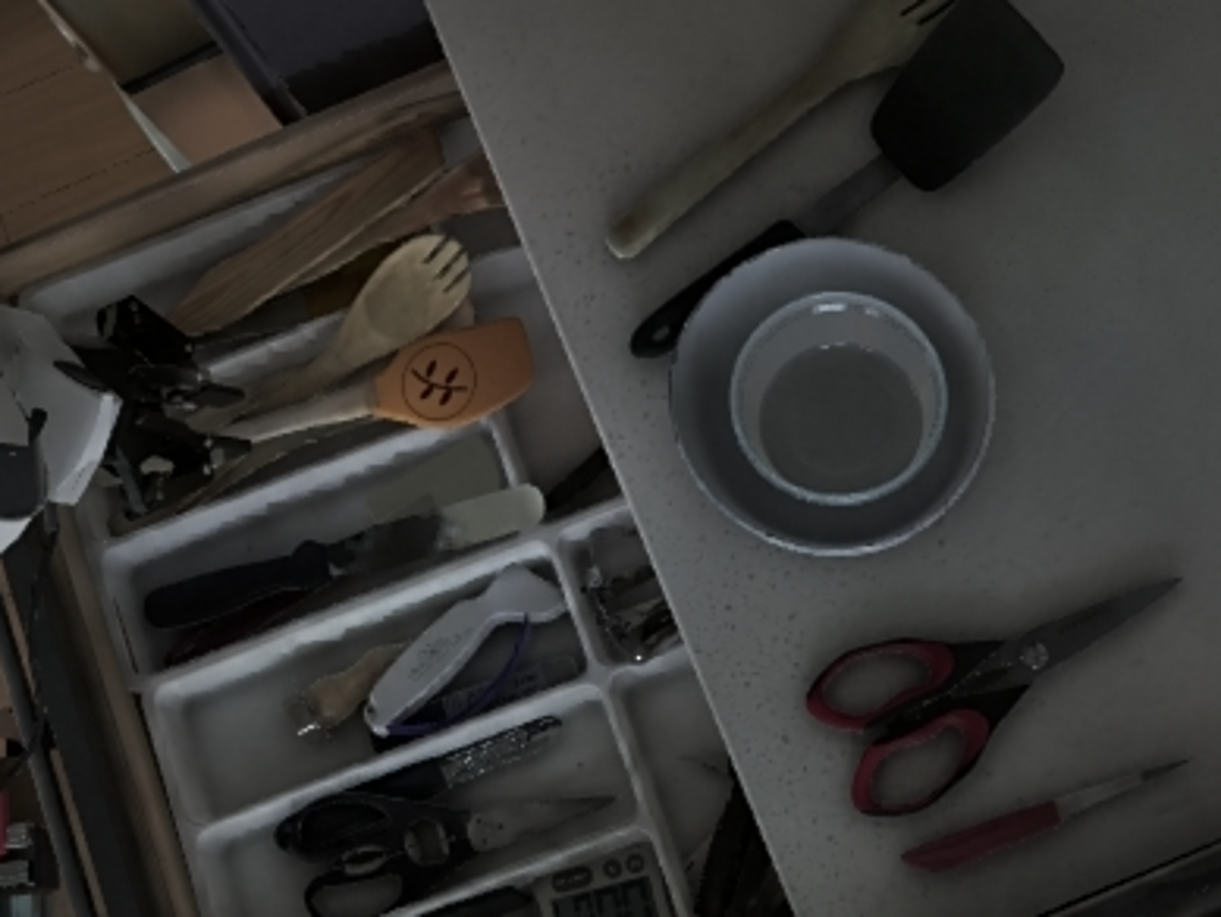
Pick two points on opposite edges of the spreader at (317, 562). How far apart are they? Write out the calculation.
Real span ≈ 27.5 cm
Endpoints: (144, 612), (542, 498)
Apparent span = √((542 - 144)² + (612 - 498)²) = 414 px
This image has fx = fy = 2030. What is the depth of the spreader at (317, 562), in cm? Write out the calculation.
Depth = focal length · real span / apparent span = 2030 · 27.5 / 414 = 134.8 cm
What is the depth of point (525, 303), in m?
1.37
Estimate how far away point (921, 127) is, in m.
1.19
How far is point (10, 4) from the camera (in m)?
2.34
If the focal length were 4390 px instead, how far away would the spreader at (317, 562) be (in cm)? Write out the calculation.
Depth = focal length · real span / apparent span = 4390 · 27.5 / 414 = 291.6 cm
